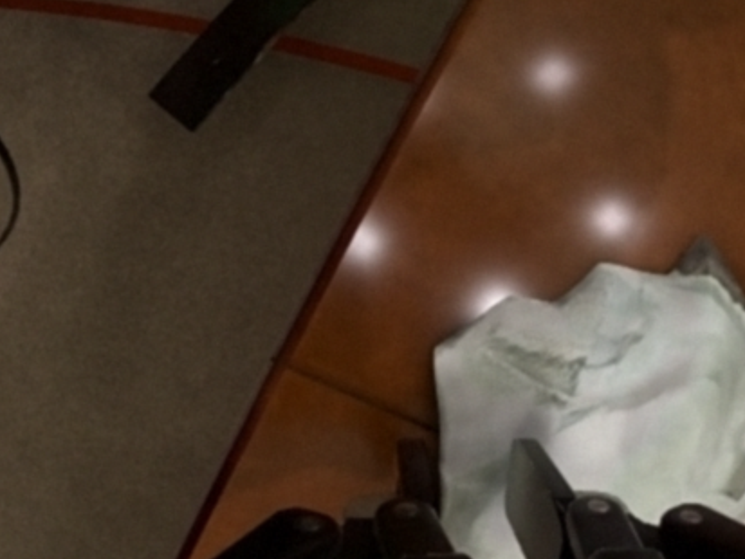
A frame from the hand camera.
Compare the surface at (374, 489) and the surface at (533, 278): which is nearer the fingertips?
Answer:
The surface at (374, 489)
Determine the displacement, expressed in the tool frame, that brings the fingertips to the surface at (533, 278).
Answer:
1.9 cm right, 4.8 cm up, 1.7 cm forward
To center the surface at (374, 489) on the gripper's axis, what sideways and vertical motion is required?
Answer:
2.3 cm left, 1.1 cm down
